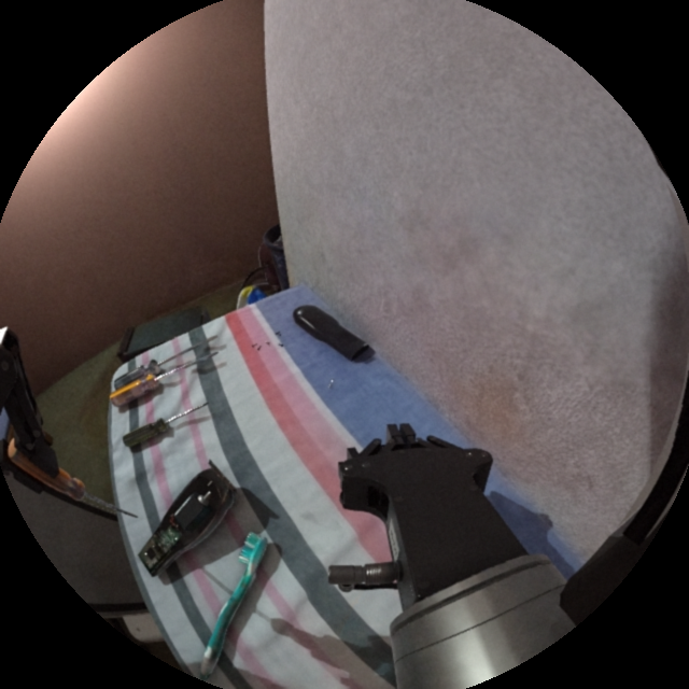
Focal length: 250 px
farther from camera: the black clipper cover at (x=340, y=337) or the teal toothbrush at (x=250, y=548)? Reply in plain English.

The black clipper cover is farther.

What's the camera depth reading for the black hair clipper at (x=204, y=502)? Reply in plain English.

164 mm or so.

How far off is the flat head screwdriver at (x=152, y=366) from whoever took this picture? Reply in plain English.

I'd estimate 277 mm.

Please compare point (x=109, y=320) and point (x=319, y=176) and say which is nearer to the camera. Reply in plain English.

I'd say point (x=319, y=176).

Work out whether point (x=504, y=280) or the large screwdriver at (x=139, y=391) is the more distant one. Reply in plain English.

The large screwdriver at (x=139, y=391) is the farther one.

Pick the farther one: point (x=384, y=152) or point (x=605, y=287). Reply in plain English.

Probably point (x=384, y=152).

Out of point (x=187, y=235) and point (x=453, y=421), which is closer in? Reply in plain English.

Point (x=453, y=421) is the nearer one.

